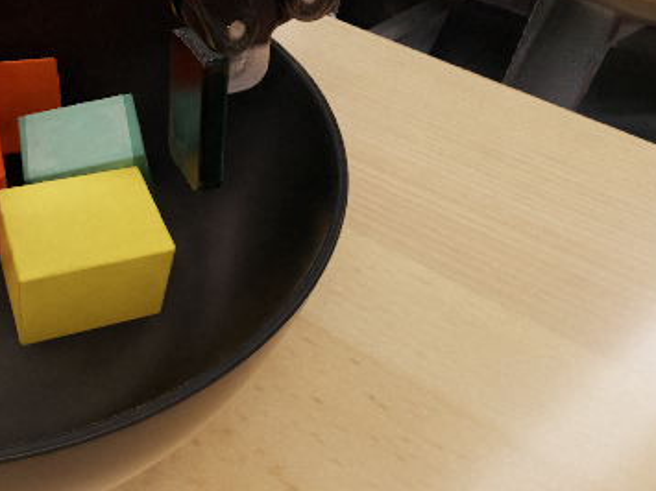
the yellow block near [61, 240] depth estimate - 18.8 cm
measured depth of the spot at [643, 423] - 23.6 cm
depth reading for the spot at [383, 351] - 23.4 cm
nearer to lens (the spot at [313, 89] / the spot at [413, 299]) - the spot at [313, 89]
depth reading for the spot at [241, 146] - 23.0 cm
